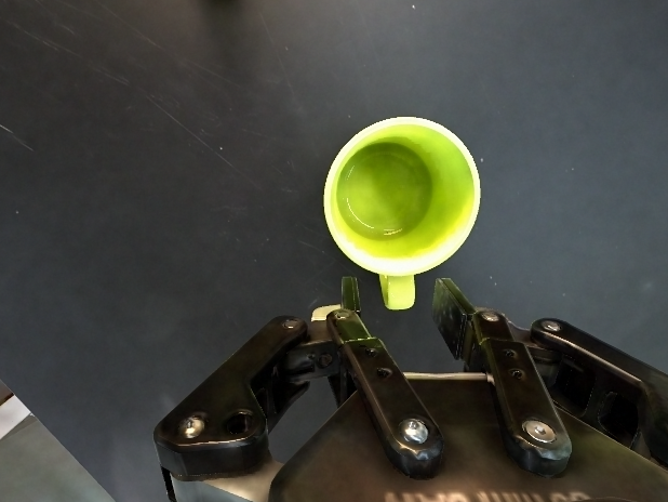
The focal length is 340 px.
- Distance of the mug from the gripper fingertips? (Unit: cm) Answer in JSON.
- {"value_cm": 12.4}
- Distance of the surface at (x=288, y=246) from the gripper fingertips? (Unit: cm) Answer in JSON.
- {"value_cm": 14.6}
- Distance of the surface at (x=144, y=54) from the gripper fingertips? (Unit: cm) Answer in JSON.
- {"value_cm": 25.6}
